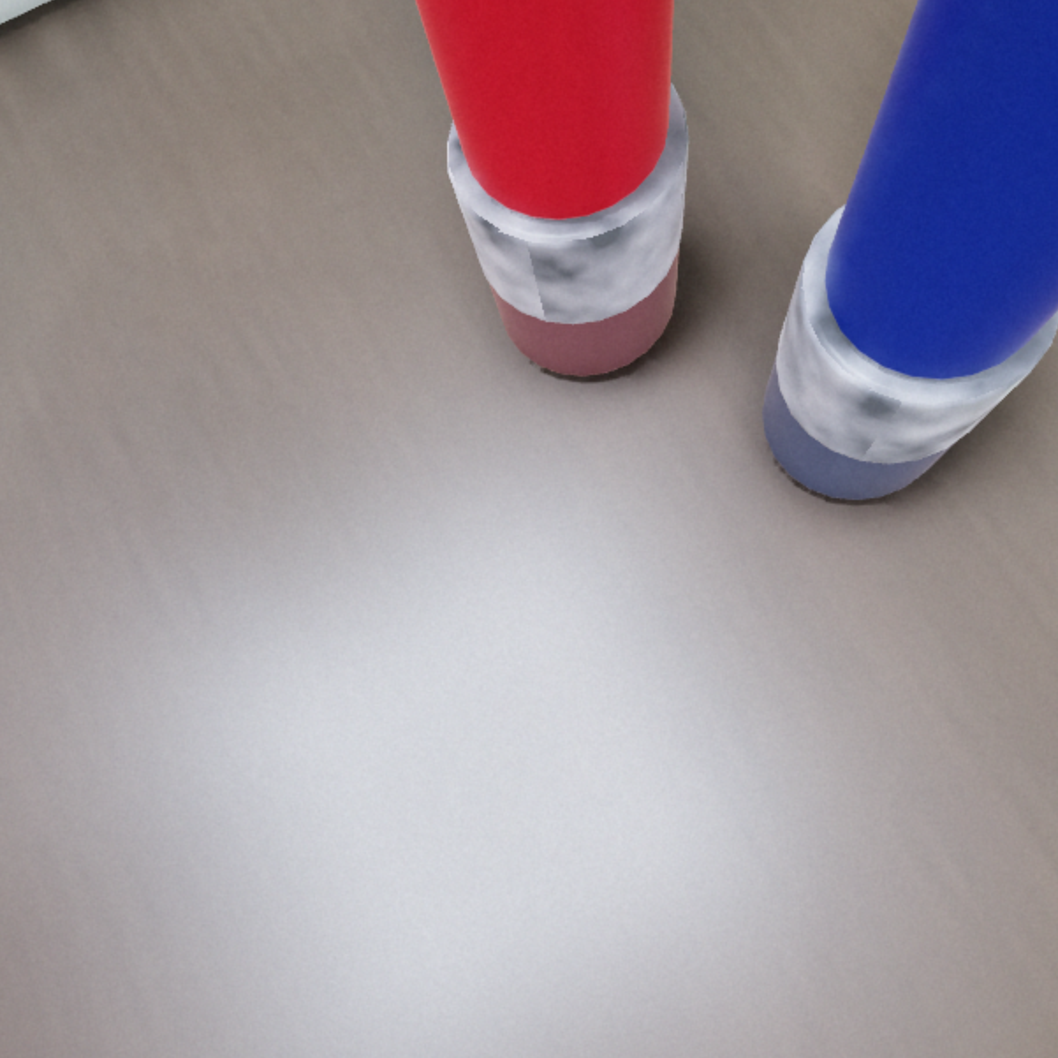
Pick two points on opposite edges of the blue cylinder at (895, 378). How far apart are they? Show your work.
Physical size ≈ 1.9 cm
Edge pixels: (783, 327), (981, 418)
Size in pixels = √((981 − 783)² + (418 − 327)²) = 218 px
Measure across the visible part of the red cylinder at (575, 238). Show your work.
Physical size ≈ 2.1 cm
Edge pixels: (477, 256), (682, 220)
Size in pixels = √((682 − 477)² + (256 − 220)²) = 208 px
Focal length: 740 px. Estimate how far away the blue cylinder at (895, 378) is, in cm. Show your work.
Depth = focal length × physical size / size in pixels = 740 × 1.9 / 218 = 6.4 cm
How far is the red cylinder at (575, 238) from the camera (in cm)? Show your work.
Depth = focal length × physical size / size in pixels = 740 × 2.1 / 208 = 7.5 cm
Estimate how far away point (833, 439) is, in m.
0.071
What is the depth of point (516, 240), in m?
0.066
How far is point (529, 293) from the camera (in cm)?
7.4
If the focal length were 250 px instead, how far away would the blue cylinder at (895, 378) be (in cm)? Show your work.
Depth = focal length × physical size / size in pixels = 250 × 1.9 / 218 = 2.2 cm
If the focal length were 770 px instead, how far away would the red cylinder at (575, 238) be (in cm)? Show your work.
Depth = focal length × physical size / size in pixels = 770 × 2.1 / 208 = 7.8 cm
